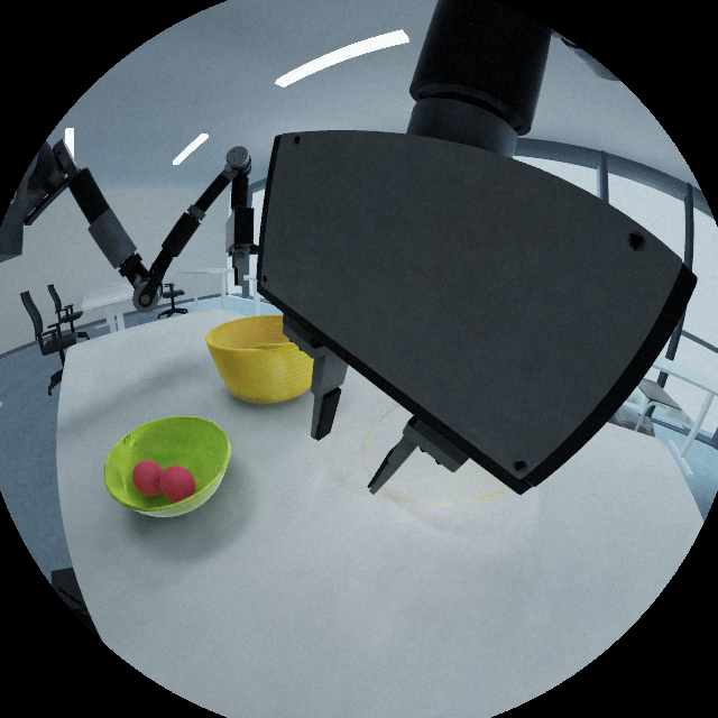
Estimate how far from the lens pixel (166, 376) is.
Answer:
45.0 cm.
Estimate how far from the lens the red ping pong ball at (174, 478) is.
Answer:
19.1 cm.
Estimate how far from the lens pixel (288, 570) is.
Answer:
16.6 cm.
